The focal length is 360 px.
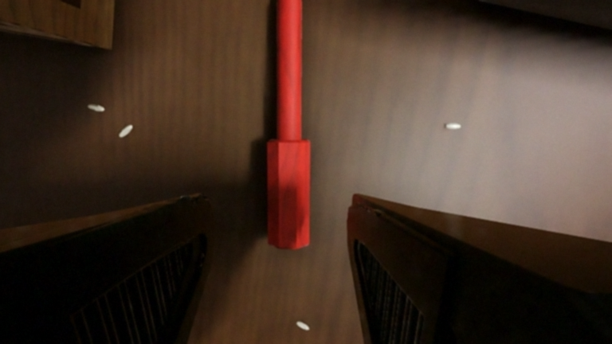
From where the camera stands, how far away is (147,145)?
0.426 ft

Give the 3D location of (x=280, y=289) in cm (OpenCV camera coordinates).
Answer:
(-1.0, 4.5, 14.0)

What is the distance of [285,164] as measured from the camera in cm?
11.6

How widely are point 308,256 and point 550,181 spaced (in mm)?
92

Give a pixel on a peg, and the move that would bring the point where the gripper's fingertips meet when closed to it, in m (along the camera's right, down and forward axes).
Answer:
[281,181], offset (-0.002, -0.009, 0.018)

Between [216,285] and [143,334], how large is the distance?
0.246 ft

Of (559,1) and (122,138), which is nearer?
(559,1)

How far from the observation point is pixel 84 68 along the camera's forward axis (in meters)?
0.12

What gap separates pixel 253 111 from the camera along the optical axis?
0.13 metres

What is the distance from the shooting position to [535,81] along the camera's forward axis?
4.88 inches

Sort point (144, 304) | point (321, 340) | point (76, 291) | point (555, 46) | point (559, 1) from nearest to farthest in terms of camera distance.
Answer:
point (76, 291) → point (144, 304) → point (559, 1) → point (555, 46) → point (321, 340)

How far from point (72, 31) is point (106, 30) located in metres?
0.02

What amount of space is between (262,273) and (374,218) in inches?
3.35

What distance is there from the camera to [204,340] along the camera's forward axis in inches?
5.68

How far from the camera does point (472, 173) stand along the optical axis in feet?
0.43

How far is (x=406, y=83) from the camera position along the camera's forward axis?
0.12 metres

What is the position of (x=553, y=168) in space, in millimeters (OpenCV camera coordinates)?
(89, -1, 130)

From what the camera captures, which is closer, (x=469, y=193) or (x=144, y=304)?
(x=144, y=304)
